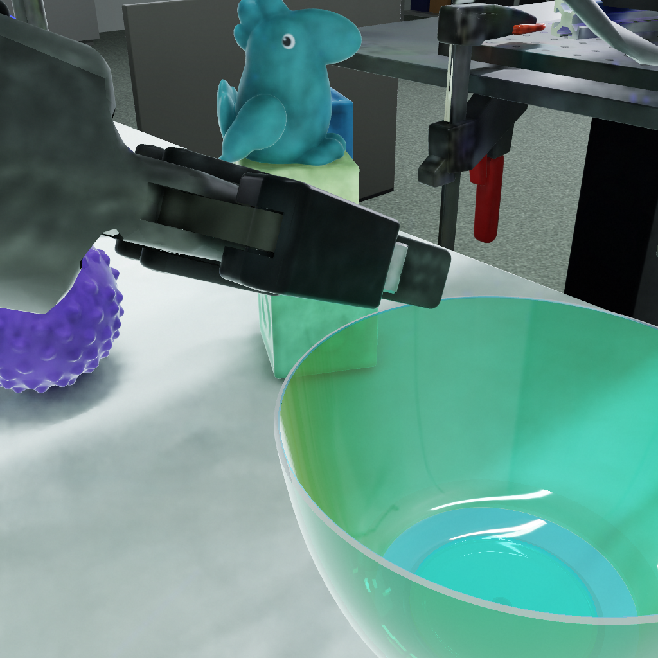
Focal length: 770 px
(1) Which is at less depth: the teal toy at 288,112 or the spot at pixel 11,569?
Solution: spot at pixel 11,569
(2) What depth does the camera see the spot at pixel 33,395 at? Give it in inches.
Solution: 15.1
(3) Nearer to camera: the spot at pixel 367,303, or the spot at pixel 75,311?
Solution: spot at pixel 367,303
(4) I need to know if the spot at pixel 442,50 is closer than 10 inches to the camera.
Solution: No
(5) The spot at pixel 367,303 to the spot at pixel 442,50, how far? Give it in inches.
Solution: 17.7
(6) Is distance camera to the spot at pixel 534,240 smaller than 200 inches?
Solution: Yes
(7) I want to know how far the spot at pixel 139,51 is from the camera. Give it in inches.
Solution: 69.1
